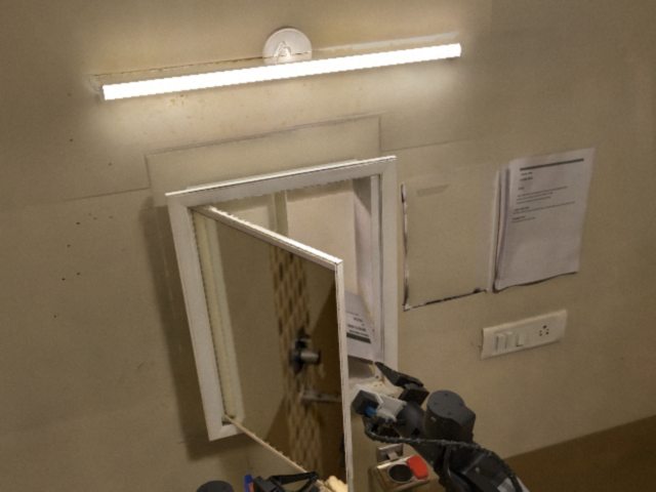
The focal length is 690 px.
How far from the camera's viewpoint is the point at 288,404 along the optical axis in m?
1.147

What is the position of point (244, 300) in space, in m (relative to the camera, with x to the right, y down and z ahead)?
(-0.134, 0.088, 1.117)

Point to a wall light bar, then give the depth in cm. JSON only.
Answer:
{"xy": [233, 76], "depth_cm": 110.7}

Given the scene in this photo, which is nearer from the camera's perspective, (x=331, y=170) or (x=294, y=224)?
(x=331, y=170)

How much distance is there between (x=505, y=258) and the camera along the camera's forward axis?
147.6 cm

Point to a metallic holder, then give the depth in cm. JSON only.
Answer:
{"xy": [403, 477], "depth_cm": 161.8}

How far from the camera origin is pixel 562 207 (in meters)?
1.466

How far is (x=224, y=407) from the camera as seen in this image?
1.317m

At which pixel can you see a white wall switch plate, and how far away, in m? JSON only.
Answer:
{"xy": [538, 330], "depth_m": 1.602}

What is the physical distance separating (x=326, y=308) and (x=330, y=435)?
24.4 cm

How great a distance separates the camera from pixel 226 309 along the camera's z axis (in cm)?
116.8

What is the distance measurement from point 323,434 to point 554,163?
0.725 m

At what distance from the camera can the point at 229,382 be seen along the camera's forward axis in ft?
4.152

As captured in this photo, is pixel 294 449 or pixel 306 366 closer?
pixel 306 366

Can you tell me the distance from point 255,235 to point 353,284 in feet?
1.375

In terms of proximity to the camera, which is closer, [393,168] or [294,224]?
[393,168]

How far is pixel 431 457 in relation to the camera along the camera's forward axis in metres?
1.073

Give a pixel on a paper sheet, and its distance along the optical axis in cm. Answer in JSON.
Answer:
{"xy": [555, 211], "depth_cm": 146.4}

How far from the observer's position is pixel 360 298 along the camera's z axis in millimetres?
1375

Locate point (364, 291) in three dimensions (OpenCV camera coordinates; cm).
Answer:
(7.1, 8.9, 135.9)

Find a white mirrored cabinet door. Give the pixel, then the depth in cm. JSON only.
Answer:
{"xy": [284, 405], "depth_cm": 115.8}

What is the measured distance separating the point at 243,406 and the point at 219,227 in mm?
369
